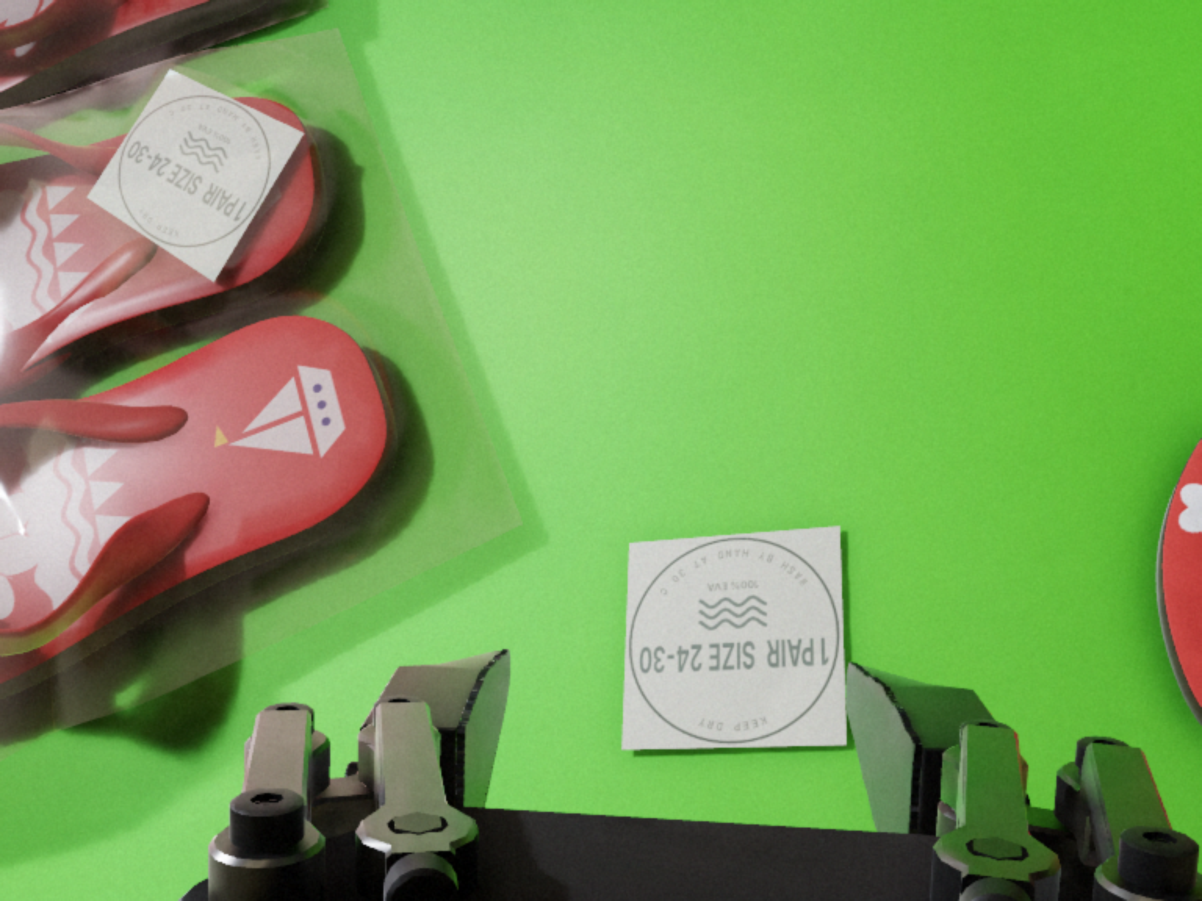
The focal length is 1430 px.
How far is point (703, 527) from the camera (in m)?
0.334
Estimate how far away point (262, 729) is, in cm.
15.3
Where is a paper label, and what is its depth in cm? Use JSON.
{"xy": [764, 640], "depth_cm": 32.0}
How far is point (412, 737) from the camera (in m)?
0.152
